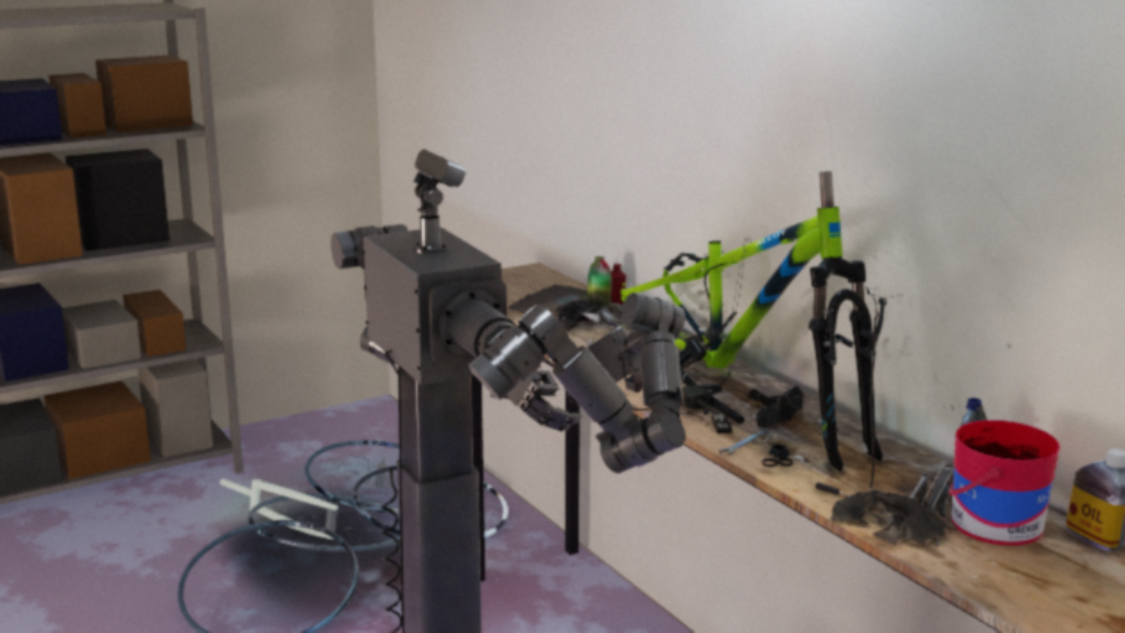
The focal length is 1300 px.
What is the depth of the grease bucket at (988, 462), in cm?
248.1
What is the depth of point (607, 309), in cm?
394.3
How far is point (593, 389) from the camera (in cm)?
232.8
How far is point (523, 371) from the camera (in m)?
2.280
